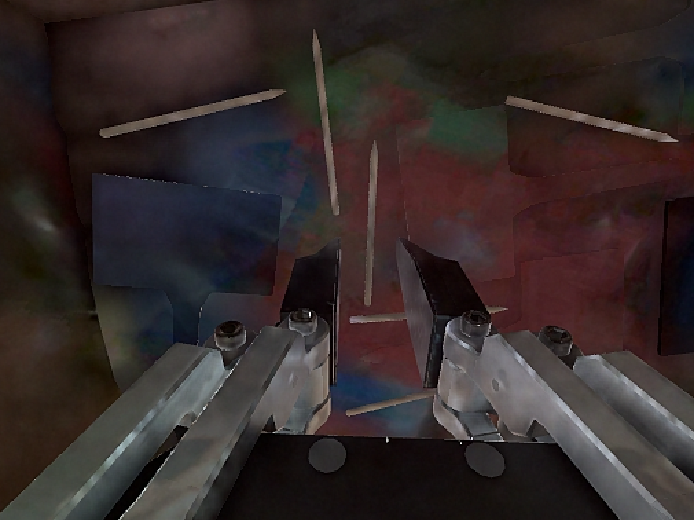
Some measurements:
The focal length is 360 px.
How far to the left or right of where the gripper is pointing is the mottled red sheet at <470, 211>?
right: 3.7 centimeters

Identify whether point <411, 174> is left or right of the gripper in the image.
right

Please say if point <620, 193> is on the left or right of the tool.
right

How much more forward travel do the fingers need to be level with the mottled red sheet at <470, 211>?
approximately 0.5 centimeters

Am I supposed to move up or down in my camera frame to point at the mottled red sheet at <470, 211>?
up

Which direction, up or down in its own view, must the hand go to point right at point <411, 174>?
up

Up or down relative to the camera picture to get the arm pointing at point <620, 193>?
up

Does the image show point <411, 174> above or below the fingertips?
above

